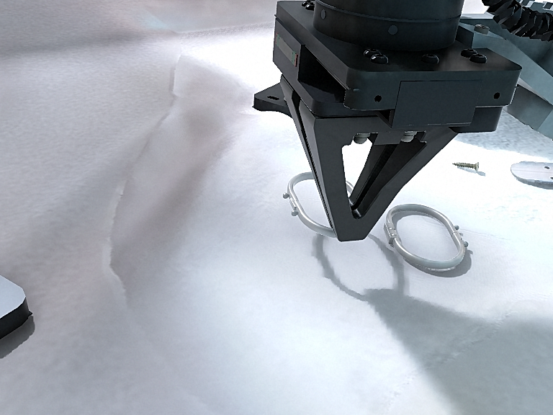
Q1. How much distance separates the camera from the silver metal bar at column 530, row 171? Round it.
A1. Approximately 0.40 m

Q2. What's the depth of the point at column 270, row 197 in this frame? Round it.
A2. Approximately 0.35 m

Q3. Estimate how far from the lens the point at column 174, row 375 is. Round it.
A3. Approximately 0.22 m

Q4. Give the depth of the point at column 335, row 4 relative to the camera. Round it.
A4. Approximately 0.20 m

